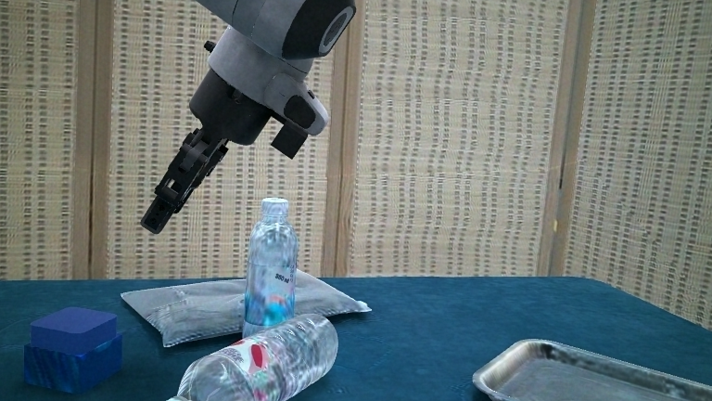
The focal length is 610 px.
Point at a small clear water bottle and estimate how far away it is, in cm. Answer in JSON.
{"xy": [261, 308], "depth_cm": 66.9}
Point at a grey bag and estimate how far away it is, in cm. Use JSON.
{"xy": [187, 320], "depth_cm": 69.7}
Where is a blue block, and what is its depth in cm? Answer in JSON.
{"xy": [83, 342], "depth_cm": 56.4}
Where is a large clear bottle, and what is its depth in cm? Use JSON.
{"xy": [298, 355], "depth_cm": 56.6}
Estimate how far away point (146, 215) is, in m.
0.605
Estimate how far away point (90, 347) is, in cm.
57.3
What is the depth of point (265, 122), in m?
0.608
